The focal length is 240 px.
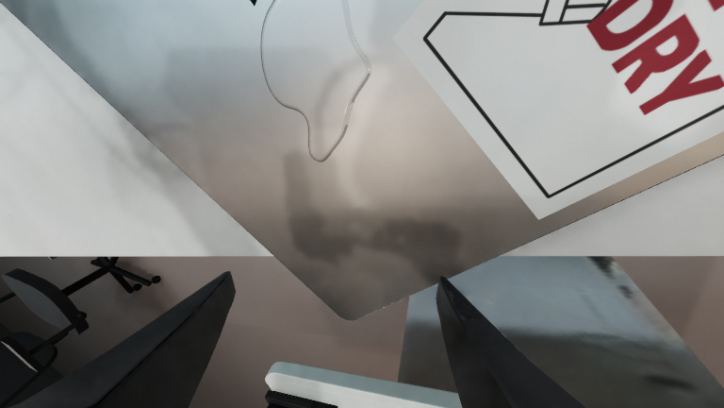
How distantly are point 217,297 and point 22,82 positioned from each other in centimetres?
26.2

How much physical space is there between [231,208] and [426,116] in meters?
0.123

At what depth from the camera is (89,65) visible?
0.129 m

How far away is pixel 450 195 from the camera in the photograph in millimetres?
103

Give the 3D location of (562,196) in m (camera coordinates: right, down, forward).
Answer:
(0.076, -0.003, 0.091)

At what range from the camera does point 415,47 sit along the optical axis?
83 millimetres

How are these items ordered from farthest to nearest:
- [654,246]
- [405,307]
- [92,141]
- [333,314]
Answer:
[333,314] → [405,307] → [92,141] → [654,246]

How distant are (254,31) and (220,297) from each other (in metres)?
0.107

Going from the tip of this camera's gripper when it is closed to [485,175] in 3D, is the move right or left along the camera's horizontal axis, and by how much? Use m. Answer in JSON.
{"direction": "right", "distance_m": 0.061}

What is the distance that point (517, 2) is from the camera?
0.071 metres

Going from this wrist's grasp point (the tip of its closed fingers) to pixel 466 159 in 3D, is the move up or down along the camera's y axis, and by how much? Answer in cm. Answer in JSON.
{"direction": "up", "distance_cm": 5.3}

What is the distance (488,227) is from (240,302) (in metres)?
1.967

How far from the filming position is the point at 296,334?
1.679 m

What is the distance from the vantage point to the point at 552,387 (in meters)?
0.061

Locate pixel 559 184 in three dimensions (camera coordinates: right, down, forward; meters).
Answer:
(0.074, -0.007, 0.089)

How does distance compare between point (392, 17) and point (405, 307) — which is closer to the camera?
point (392, 17)

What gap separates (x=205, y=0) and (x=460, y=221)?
0.139 m

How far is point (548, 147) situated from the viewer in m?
0.085

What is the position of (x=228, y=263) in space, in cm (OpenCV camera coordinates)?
(-85.1, 38.2, 153.2)

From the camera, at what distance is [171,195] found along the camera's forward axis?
195mm

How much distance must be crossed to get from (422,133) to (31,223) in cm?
49.0

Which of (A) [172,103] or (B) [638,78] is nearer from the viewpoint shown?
(B) [638,78]

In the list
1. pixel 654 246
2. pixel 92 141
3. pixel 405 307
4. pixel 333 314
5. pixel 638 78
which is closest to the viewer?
pixel 638 78

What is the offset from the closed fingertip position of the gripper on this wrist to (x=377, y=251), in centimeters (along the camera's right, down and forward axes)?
(2.0, -0.9, 2.0)

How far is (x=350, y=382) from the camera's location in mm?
264

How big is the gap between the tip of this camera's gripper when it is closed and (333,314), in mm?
1494

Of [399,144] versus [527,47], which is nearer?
[527,47]
